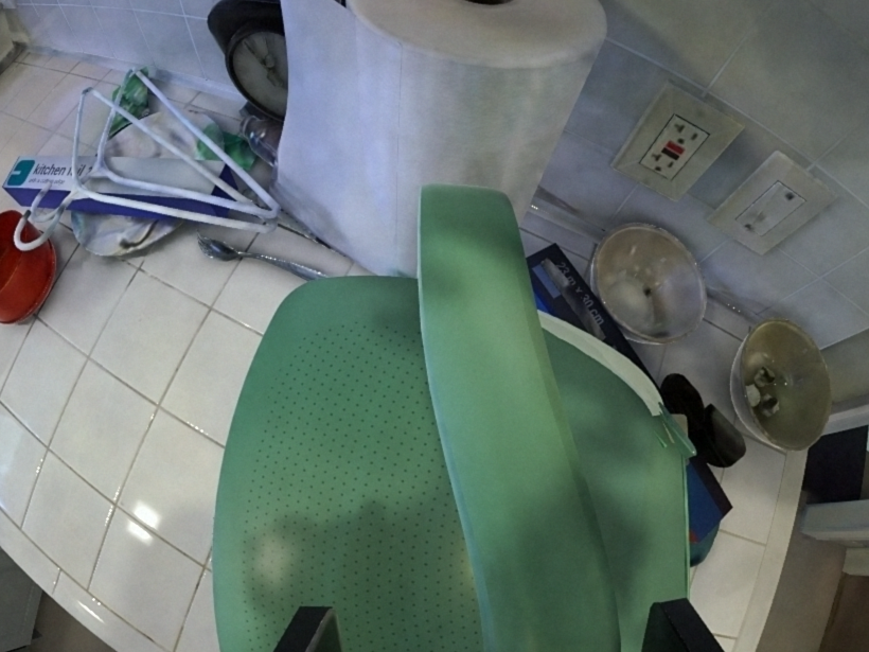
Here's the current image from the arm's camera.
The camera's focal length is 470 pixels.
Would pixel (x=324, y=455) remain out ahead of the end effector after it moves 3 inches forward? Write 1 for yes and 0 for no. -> 1
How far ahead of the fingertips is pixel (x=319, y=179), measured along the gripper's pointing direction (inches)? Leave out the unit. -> 12.3
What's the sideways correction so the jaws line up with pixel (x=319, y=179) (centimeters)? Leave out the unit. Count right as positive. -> -14.2
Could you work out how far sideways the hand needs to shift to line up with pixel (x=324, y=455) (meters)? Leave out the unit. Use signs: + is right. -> -0.067
